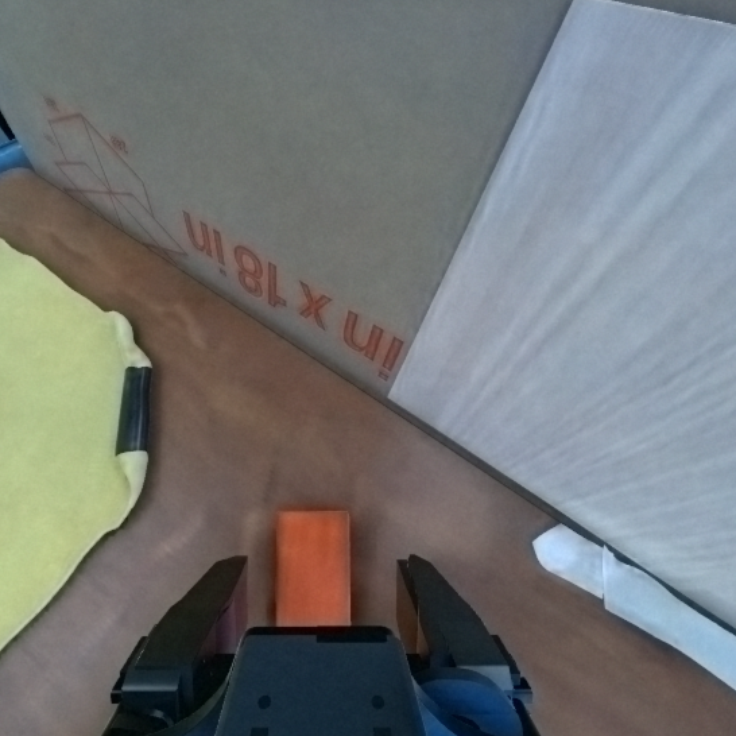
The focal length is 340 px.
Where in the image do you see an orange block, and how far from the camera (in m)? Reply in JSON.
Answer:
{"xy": [314, 570], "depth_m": 0.126}

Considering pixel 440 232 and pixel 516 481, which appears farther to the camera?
pixel 516 481

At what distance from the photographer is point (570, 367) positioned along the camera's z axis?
0.122 meters

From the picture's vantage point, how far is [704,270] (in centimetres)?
9.1

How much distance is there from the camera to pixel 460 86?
0.310 feet

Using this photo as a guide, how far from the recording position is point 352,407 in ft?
0.610

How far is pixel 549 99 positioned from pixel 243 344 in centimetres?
16.7

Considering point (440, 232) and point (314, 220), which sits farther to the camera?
point (314, 220)

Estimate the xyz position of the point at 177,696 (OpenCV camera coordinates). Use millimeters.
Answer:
(-43, 72, 64)

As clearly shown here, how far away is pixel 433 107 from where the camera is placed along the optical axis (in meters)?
0.100

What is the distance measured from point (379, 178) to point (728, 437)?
0.418 ft

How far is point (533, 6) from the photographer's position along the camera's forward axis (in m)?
0.081

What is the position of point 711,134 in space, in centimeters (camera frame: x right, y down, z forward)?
(6.3, -4.4, 7.9)

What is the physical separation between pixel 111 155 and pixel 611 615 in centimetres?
34.5

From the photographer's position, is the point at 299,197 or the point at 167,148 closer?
the point at 299,197

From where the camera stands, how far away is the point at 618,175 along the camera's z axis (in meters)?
0.089

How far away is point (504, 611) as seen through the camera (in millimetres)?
146

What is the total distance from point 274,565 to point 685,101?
0.596 ft
